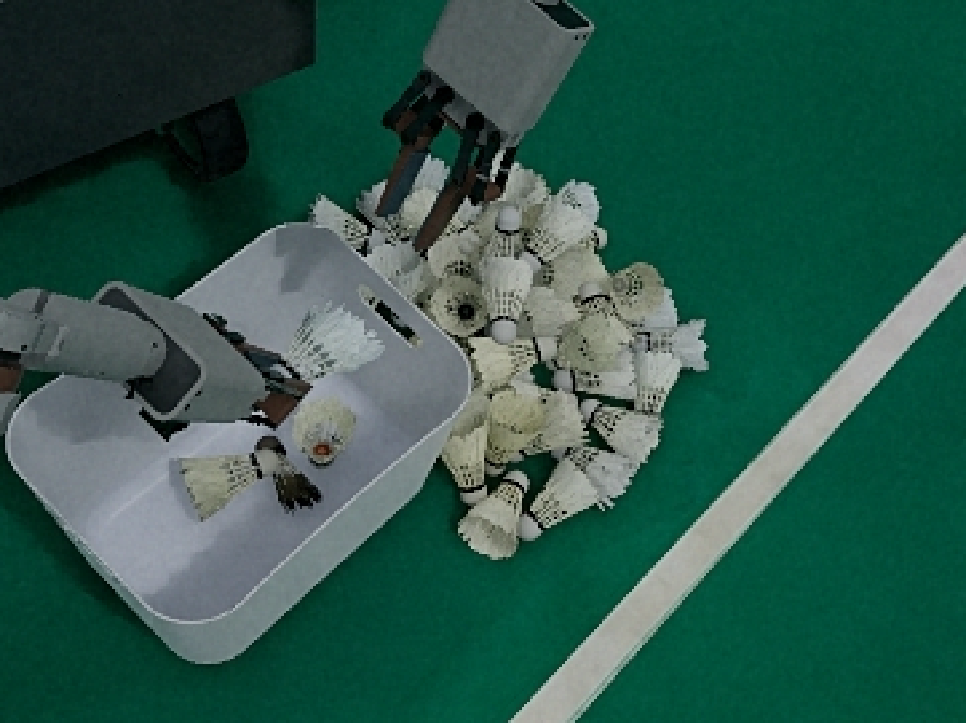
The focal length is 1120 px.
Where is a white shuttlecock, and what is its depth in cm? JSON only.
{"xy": [341, 338], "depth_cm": 84.1}
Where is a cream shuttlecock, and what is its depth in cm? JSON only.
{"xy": [499, 370], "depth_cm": 110.6}
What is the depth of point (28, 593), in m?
0.991
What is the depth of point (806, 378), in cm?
127.3
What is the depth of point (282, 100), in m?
1.291
